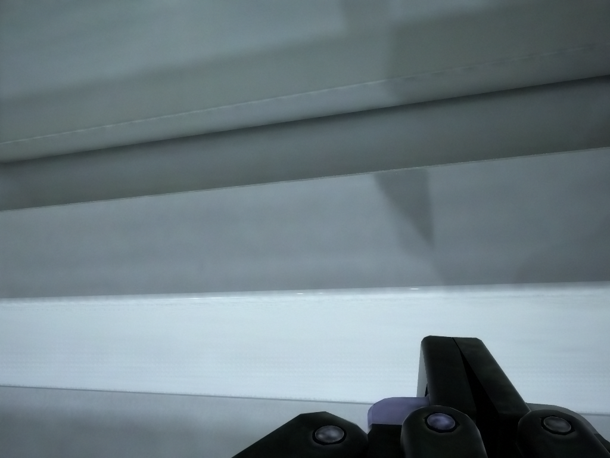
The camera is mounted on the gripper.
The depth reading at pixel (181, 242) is 9 inches.
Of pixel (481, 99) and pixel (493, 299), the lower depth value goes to pixel (493, 299).
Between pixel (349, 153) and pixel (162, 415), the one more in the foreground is pixel (349, 153).
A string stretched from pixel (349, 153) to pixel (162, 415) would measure 32 inches.
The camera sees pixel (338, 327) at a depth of 10 inches.
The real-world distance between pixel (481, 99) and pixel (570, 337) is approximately 3 inches.
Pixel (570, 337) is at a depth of 10 inches.
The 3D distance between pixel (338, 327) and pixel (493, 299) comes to 3 inches.
